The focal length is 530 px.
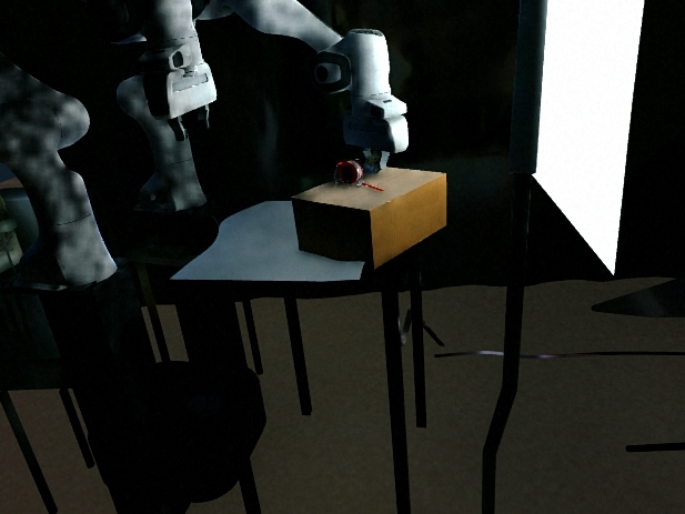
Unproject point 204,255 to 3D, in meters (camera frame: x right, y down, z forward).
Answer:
(-0.320, -0.003, 1.229)

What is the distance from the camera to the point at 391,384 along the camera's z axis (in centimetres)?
114.8

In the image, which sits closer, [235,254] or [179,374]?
[235,254]

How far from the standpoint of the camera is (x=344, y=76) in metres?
1.151

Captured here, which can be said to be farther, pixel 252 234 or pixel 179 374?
pixel 179 374

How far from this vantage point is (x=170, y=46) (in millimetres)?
895

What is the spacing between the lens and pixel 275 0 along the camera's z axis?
1.189 meters

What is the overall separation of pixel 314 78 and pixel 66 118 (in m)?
0.525

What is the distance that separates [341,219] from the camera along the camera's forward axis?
1.078 metres

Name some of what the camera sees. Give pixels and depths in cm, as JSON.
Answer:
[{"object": "cardboard box", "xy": [346, 219], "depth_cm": 106.7}]

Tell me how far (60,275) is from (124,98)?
0.541 metres

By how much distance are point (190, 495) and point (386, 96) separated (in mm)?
1200

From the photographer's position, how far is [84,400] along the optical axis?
4.092 ft

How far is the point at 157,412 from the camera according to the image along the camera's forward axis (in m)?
1.344

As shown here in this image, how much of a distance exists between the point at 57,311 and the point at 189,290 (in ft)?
1.778

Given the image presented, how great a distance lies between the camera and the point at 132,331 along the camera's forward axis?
4.085 feet

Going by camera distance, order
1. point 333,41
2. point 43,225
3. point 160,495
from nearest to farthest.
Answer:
point 43,225, point 333,41, point 160,495

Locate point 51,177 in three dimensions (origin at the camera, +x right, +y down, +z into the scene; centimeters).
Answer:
(-57.5, -15.8, 103.6)
